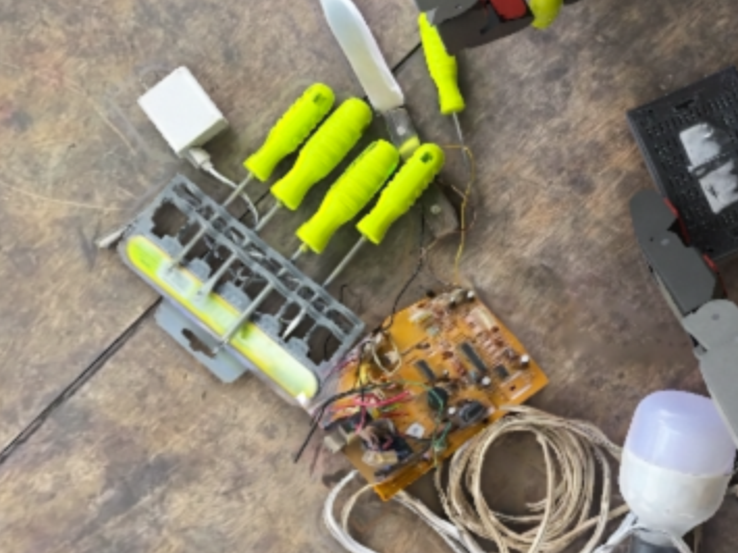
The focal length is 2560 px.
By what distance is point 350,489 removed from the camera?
1.99 metres

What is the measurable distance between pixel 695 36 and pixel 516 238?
21.4cm

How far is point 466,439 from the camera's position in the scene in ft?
6.44

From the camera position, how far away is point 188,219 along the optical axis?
6.699ft

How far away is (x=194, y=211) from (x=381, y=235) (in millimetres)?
154

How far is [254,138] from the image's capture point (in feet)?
6.72

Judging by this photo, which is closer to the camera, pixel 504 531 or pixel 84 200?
pixel 504 531

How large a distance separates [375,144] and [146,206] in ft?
0.63

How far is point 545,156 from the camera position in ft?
6.60

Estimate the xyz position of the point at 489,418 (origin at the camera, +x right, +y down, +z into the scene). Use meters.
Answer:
(0.093, 0.110, 1.969)

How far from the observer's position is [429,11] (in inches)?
70.23

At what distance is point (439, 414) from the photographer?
194.6cm

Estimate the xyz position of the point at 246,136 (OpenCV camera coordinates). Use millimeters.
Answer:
(-97, -112, 2048)

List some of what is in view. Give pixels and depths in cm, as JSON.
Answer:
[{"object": "white led bulb", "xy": [676, 466], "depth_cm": 187.1}, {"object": "beige coiled cord", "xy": [570, 441], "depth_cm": 194.9}, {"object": "black electronic box", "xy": [699, 121], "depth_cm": 197.6}, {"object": "orange circuit board", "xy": [437, 373], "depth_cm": 197.9}]

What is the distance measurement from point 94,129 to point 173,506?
31.1 centimetres

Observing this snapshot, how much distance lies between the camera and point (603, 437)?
6.437ft
